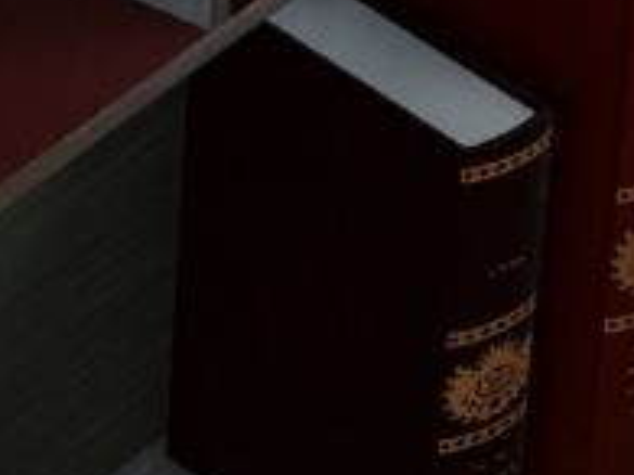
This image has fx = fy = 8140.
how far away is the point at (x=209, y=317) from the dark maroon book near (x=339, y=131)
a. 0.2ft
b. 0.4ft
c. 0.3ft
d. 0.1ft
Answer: b
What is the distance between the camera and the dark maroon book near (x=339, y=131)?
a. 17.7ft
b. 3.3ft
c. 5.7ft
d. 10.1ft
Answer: d
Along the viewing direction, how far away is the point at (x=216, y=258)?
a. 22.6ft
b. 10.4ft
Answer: b
